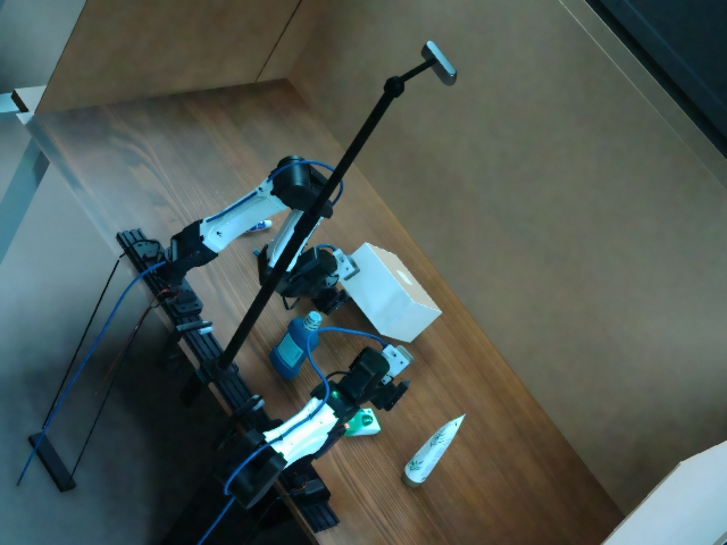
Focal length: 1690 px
How far back from the lens is point <100, 16> in meters? Number only. -> 3.64
Tell me the distance between the blue mouthwash bottle at <284, 365> and point <358, 119>. Answer in meters. Number only. -> 0.86
From the camera, how far is the blue mouthwash bottle at <284, 365> in meters? Number only. -> 3.55
Work out how far point <100, 16> is from point <369, 159>. Answer in meters. Number only. -> 0.84
What's the distance to point <473, 130> from the camera position in meters? Number only. -> 3.91
how far between point <52, 477> and point <632, 288>
Answer in meters. Number only. -> 1.46
How far away does point <358, 119> sit from the point where this was shot in meters? Number only. -> 4.17
